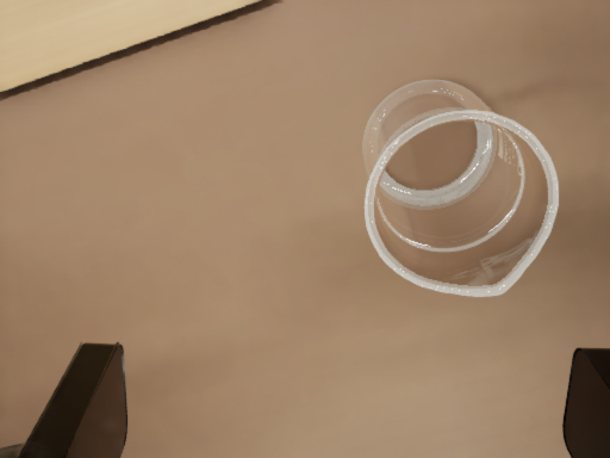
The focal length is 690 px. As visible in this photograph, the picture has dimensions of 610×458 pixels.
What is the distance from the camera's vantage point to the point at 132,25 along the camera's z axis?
8.05 inches

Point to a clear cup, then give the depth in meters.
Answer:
(443,220), 0.196 meters

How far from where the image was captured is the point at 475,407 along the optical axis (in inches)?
10.62

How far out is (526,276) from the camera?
0.813ft

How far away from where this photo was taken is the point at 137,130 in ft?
0.755

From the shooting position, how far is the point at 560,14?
0.213 m

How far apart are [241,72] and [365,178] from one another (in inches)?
2.14

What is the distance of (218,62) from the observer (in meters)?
0.221

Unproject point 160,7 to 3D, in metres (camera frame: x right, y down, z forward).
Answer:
(-0.043, -0.065, 0.202)

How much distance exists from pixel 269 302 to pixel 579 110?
12.5cm

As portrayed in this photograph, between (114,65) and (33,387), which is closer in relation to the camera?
(114,65)

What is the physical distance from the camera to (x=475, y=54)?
21.8cm

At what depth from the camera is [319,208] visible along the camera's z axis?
0.239 meters

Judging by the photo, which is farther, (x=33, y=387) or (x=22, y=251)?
(x=33, y=387)

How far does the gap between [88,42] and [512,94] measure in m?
0.134

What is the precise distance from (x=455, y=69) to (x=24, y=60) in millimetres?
134

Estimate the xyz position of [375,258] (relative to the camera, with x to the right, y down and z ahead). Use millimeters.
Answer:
(25, 10, 246)

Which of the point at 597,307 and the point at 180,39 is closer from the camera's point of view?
the point at 180,39
